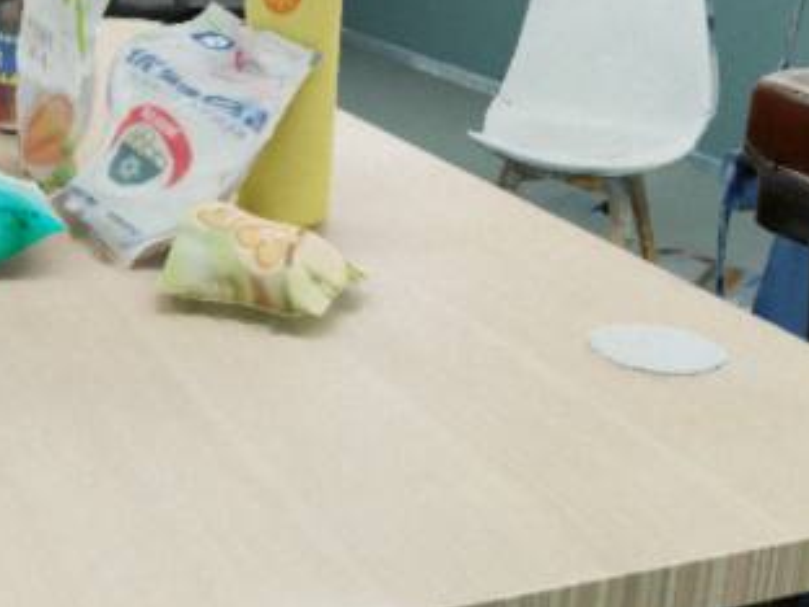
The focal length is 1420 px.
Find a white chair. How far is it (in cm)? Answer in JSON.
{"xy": [613, 167], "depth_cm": 261.6}
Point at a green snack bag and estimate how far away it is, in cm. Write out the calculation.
Location: (257, 271)
Edges: (171, 243), (368, 279)
Size in the image = sqrt((368 - 171)**2 + (279 - 243)**2) = 200 px
Real size ~ 11.1 cm
Distance from the camera = focal length * real size / size in the image = 1420 * 11.1 / 200 = 78.8 cm
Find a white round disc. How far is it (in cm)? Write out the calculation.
Location: (659, 348)
Edges: (586, 340), (725, 357)
Size in the image = sqrt((725 - 586)**2 + (357 - 340)**2) = 140 px
Real size ~ 7.5 cm
Distance from the camera = focal length * real size / size in the image = 1420 * 7.5 / 140 = 76.1 cm
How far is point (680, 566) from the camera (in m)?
0.538
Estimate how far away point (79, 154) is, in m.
1.082
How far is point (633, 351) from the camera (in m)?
0.759
